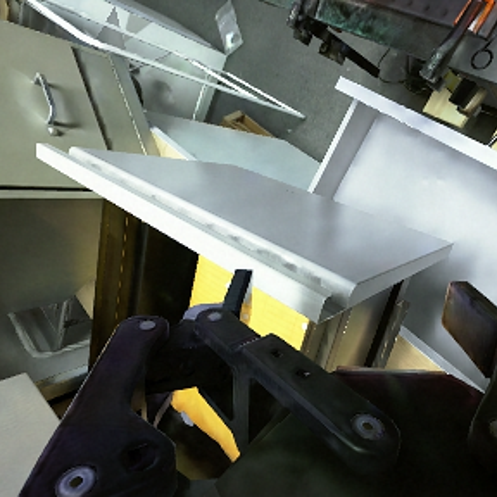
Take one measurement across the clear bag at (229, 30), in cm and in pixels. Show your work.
Actual size ~ 23.4 cm
Edge pixels: (222, 7), (235, 49)
Size in pixels = sqrt((235 - 222)**2 + (49 - 7)**2) = 44 px
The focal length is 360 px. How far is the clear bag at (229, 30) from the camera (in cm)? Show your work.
Depth = focal length * actual size / size in pixels = 360 * 23.4 / 44 = 191.5 cm
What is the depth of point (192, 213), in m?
0.293
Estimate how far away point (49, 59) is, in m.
0.695
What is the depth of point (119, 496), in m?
0.056
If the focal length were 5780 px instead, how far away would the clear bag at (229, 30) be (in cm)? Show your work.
Depth = focal length * actual size / size in pixels = 5780 * 23.4 / 44 = 3073.9 cm
